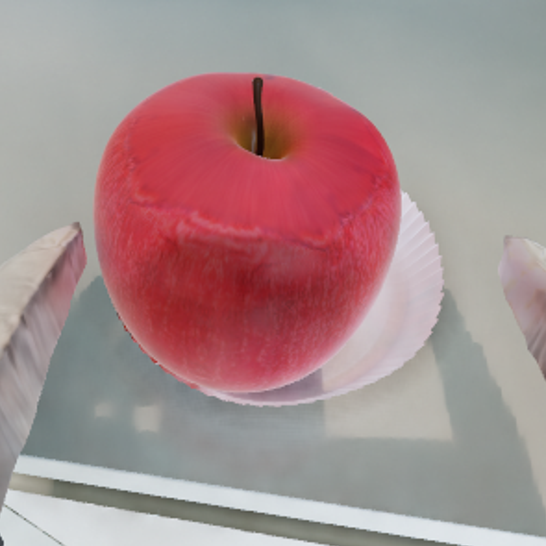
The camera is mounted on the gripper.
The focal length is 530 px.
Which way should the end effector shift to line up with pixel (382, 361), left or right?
Right
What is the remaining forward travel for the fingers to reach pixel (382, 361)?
Around 0.8 centimetres
